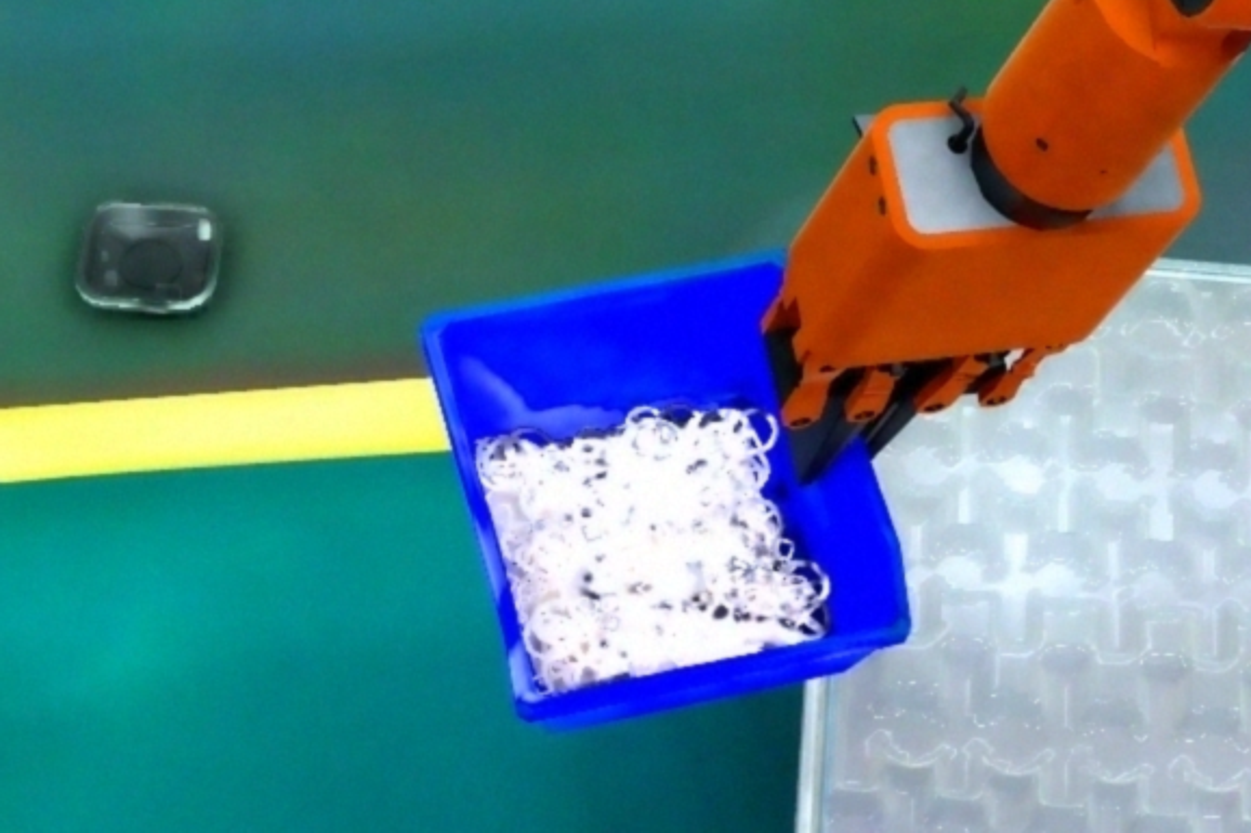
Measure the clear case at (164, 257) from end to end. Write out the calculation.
Actual size ~ 5.1 cm
Opposite edges: (78, 251), (218, 261)
Apparent size = sqrt((218 - 78)**2 + (261 - 251)**2) = 140 px
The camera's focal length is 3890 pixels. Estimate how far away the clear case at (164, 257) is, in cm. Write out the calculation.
Distance from the camera = focal length * actual size / apparent size = 3890 * 5.1 / 140 = 141.7 cm
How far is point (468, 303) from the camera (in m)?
1.428
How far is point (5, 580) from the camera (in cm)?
134.0
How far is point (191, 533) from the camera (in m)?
1.357
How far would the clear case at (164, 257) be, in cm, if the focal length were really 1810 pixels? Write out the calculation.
Distance from the camera = focal length * actual size / apparent size = 1810 * 5.1 / 140 = 65.9 cm
